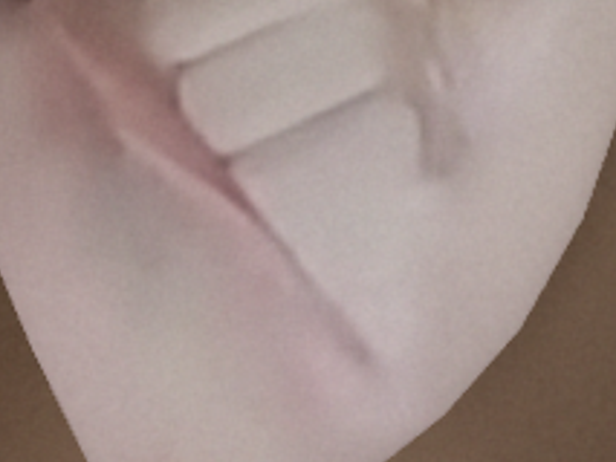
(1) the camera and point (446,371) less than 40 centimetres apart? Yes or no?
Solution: no
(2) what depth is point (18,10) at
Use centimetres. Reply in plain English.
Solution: The camera is 80.4 centimetres from point (18,10).
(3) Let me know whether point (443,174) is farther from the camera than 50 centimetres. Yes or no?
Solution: yes
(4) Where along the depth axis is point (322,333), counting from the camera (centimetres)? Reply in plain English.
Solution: The camera is 79.9 centimetres from point (322,333).
